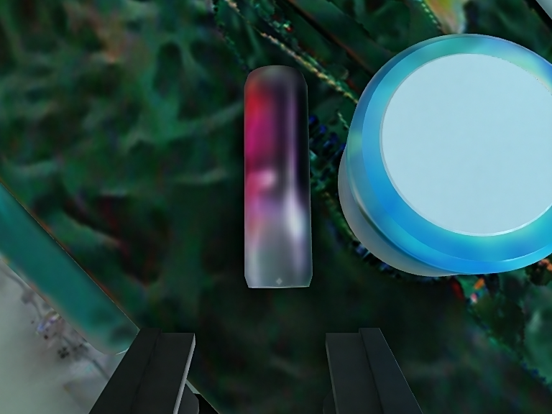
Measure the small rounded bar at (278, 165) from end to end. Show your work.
Physical span ≈ 5.9 cm
Edges: (278, 65), (278, 288)
Span in pixels = 288 - 65 = 223 px
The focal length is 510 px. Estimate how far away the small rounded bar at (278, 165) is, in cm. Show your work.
Depth = focal length × physical span / span in pixels = 510 × 5.9 / 223 = 13.5 cm
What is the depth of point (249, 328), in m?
0.143
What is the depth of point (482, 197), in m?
0.107
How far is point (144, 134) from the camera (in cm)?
15.4
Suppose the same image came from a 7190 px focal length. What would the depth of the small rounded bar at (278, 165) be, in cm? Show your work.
Depth = focal length × physical span / span in pixels = 7190 × 5.9 / 223 = 190.2 cm
